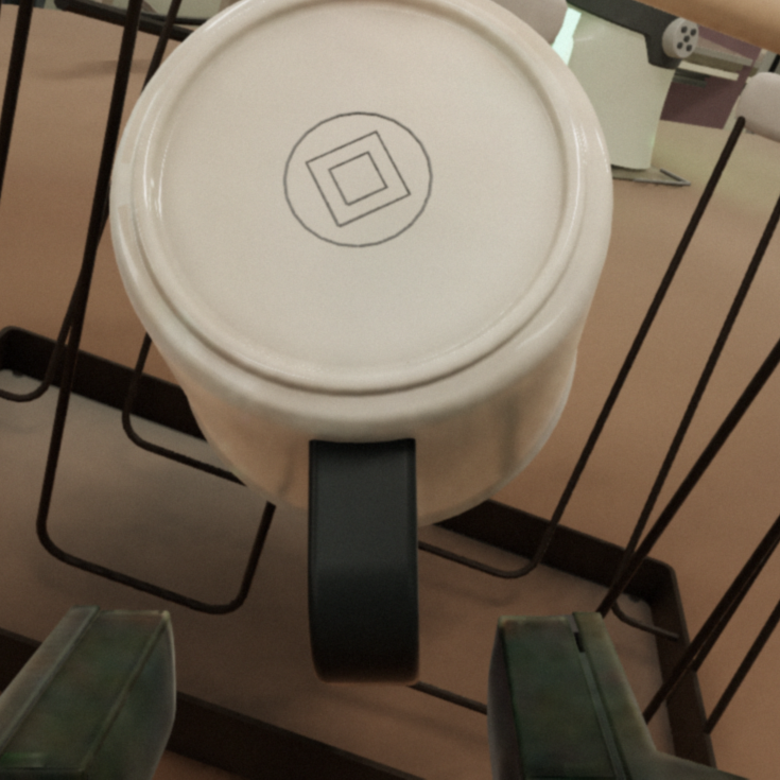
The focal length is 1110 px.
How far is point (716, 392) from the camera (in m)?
0.555
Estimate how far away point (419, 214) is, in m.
0.179
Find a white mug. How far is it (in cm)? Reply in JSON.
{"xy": [348, 218], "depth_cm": 17.9}
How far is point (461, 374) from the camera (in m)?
0.170
